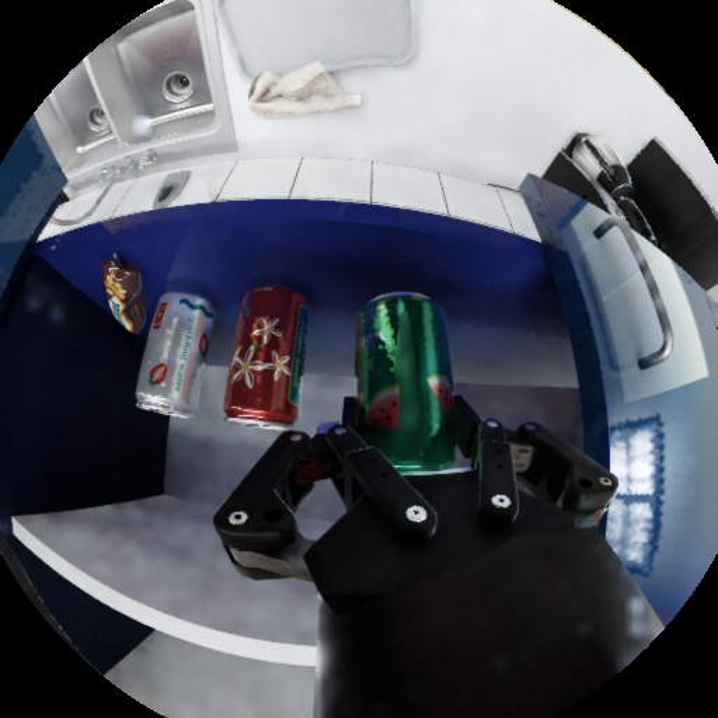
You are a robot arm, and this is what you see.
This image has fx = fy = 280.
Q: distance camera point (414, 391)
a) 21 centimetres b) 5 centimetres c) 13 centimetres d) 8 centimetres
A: c) 13 centimetres
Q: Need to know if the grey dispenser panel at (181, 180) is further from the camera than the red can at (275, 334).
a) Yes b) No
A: a) Yes
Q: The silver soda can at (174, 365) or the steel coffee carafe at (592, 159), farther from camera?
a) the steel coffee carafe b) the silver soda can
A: a) the steel coffee carafe
